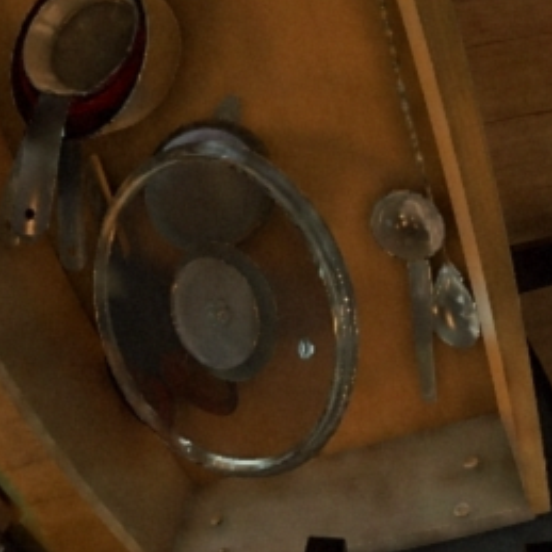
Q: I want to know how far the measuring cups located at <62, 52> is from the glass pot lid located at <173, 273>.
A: ~13.7 centimetres
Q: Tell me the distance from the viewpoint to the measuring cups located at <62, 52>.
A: ~24.4 centimetres
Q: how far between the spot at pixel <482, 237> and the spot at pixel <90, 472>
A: ~25.3 centimetres
